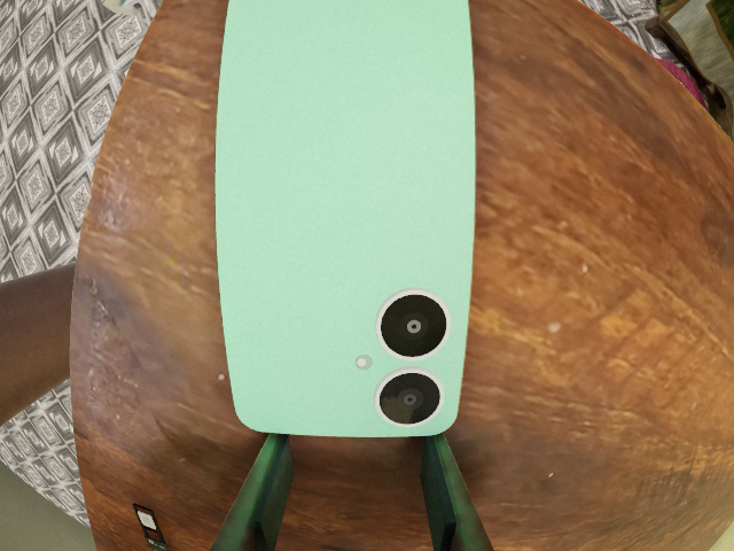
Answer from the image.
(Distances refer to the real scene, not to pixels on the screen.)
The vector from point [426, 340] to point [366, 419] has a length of three centimetres.
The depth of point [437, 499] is nine centimetres.
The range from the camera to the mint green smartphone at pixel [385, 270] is ten centimetres.
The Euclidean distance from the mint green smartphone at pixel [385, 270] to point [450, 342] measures three centimetres.
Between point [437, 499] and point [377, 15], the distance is fourteen centimetres.
